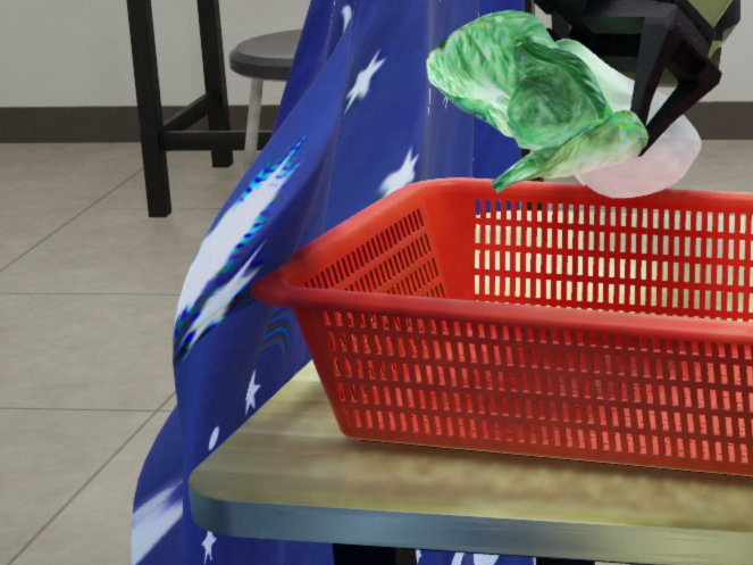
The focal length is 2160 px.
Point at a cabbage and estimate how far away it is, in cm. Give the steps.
Position in the image: (509, 85)
Endpoints: (436, 46), (647, 194)
Size in the image = sqrt((647 - 436)**2 + (194 - 46)**2) = 258 px
Actual size ~ 16.4 cm
Depth = focal length * actual size / size in the image = 2160 * 16.4 / 258 = 137.3 cm
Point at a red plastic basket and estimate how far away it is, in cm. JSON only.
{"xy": [420, 325], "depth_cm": 140.7}
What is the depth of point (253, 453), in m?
1.284
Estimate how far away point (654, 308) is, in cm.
141.5
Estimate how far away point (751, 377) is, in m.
1.352
